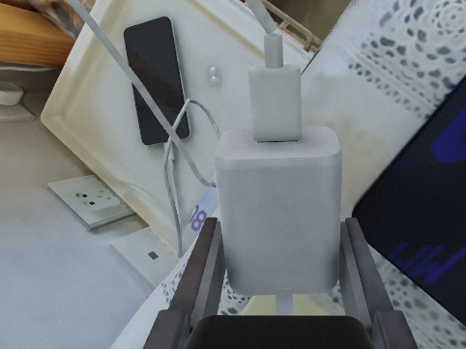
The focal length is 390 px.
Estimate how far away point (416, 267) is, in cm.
22.1
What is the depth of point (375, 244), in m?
0.228
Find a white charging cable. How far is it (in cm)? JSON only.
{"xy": [95, 26], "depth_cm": 17.8}
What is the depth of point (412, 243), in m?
0.221
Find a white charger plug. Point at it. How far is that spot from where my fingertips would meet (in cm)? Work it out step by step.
Where the fingertips would meet: at (281, 239), depth ≈ 14.7 cm
White charger plug: at (285, 210), depth ≈ 11.8 cm
Forward = object depth − fingertip depth = 11.8 − 14.7 = -2.9 cm
Right of the fingertips ≈ 0.1 cm
Down from the fingertips ≈ -1.6 cm
Distance = √(forward² + right² + down²) = √((-2.9)² + 0.1² + (-1.6)²) = 3.3 cm
